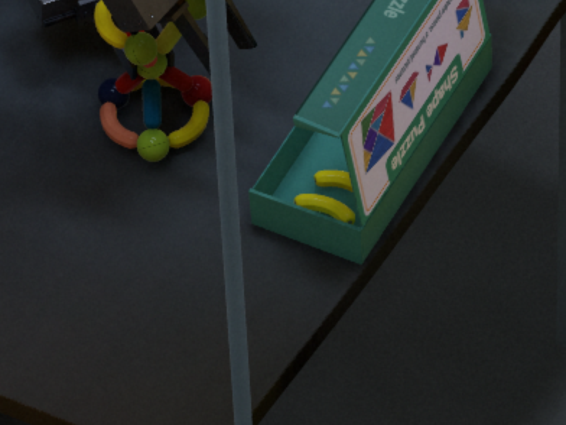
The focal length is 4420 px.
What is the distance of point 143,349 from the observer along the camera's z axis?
4439 millimetres

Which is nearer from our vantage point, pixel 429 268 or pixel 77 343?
pixel 77 343

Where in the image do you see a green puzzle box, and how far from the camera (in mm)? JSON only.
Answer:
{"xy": [422, 49], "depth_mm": 4504}

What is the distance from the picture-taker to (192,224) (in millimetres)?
4551

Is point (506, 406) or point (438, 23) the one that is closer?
point (438, 23)

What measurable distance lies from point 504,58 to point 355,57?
0.297 m

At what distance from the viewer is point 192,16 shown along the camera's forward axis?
453.6 cm

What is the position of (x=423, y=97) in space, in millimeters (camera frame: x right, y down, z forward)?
(144, -118, 4531)

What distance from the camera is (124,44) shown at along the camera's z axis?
4.501m

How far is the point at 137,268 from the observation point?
14.806 ft

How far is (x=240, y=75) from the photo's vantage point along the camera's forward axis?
184.77 inches

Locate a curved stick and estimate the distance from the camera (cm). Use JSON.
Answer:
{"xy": [178, 140], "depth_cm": 460.3}

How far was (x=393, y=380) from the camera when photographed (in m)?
5.369

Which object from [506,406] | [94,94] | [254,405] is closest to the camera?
[254,405]

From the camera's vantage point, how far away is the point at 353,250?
4.495 m

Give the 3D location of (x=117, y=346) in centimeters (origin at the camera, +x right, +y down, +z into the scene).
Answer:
(-16.6, 13.4, 444.3)

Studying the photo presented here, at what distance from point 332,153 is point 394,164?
121mm

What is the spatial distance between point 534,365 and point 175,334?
3.341ft

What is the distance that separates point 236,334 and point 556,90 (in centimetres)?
190.6
